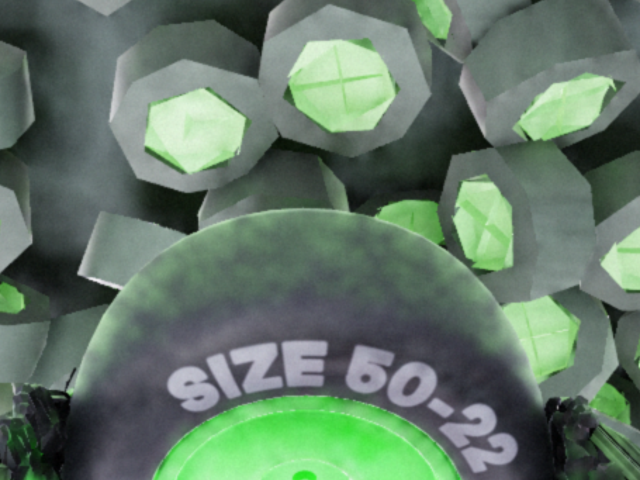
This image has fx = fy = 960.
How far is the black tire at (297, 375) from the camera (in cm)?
9.2
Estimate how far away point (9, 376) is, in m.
0.299
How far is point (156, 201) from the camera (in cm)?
34.6
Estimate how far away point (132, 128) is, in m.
0.271
